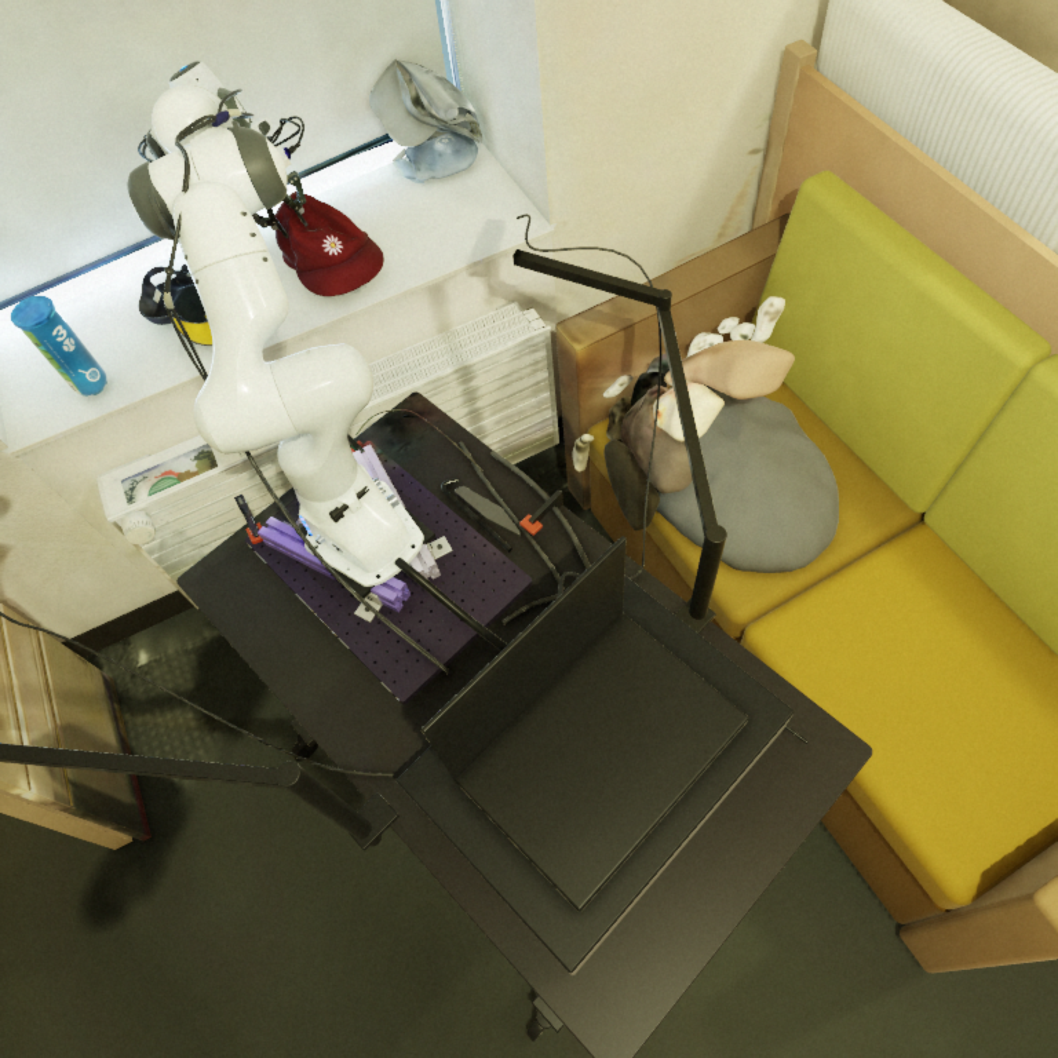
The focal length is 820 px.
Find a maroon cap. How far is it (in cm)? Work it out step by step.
Location: (331, 256)
Edge pixels: (295, 269), (351, 220)
Apparent size = sqrt((351 - 295)**2 + (269 - 220)**2) = 74 px
True size ~ 16.3 cm
Depth = focal length * true size / apparent size = 820 * 16.3 / 74 = 180.6 cm
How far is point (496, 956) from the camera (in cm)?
180.9
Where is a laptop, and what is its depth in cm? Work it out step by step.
Location: (606, 737)
Edge pixels: (495, 825), (673, 655)
Apparent size = sqrt((673 - 495)**2 + (825 - 655)**2) = 246 px
True size ~ 35.8 cm
Depth = focal length * true size / apparent size = 820 * 35.8 / 246 = 119.3 cm
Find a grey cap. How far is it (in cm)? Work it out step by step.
Location: (418, 117)
Edge pixels: (369, 104), (466, 98)
Apparent size = sqrt((466 - 369)**2 + (104 - 98)**2) = 97 px
True size ~ 22.7 cm
Depth = focal length * true size / apparent size = 820 * 22.7 / 97 = 191.9 cm
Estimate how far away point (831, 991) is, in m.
1.726
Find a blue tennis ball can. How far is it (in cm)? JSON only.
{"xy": [69, 356], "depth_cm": 159.3}
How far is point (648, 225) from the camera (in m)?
1.991
